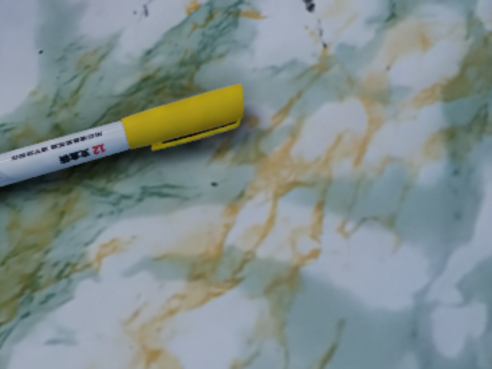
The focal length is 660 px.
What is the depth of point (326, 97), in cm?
23.5
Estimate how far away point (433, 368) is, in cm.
20.6
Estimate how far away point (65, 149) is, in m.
0.216
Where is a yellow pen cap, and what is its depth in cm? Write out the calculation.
Pixel: (156, 129)
Edge pixels: (127, 138), (243, 103)
Apparent size = √((243 − 127)² + (138 − 103)²) = 121 px
Real size ≈ 4.0 cm
Depth = focal length × real size ÷ apparent size = 660 × 4.0 ÷ 121 = 21.8 cm
